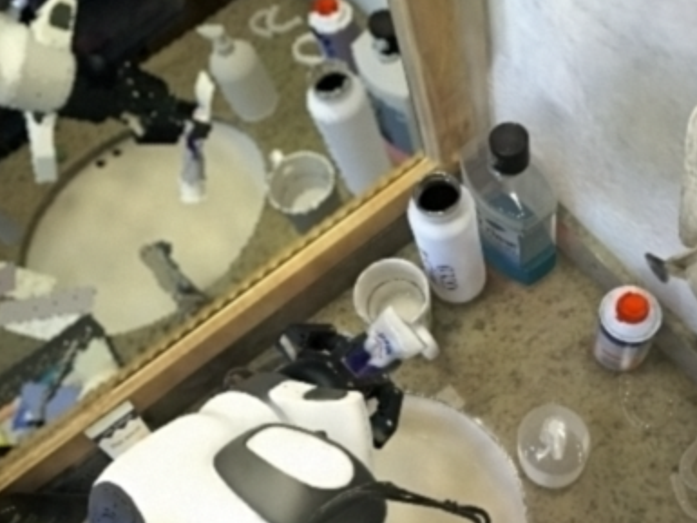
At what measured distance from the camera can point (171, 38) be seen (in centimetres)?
55.7

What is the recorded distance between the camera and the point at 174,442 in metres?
0.476

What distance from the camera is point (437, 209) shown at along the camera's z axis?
863mm

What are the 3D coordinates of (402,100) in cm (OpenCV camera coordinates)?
(5.9, -17.4, 79.2)

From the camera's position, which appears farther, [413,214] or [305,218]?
[305,218]

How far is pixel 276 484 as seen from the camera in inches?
17.31

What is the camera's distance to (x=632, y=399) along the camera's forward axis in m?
0.882

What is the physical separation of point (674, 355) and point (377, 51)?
0.503 meters

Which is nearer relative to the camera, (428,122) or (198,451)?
(198,451)

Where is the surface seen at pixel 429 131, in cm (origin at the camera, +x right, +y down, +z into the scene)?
(9.4, -15.0, 84.3)

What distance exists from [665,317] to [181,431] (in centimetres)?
58.3

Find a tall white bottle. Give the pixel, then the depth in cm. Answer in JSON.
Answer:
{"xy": [453, 283], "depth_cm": 89.8}

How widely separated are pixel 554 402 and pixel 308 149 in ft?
1.419

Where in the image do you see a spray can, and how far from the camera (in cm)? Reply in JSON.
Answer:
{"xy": [621, 337], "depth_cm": 79.2}

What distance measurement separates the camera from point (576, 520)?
0.845 meters

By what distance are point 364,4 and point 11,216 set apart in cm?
34.8

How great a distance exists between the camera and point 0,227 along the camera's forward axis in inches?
23.52

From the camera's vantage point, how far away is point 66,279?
690 millimetres

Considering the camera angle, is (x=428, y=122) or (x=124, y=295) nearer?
(x=124, y=295)
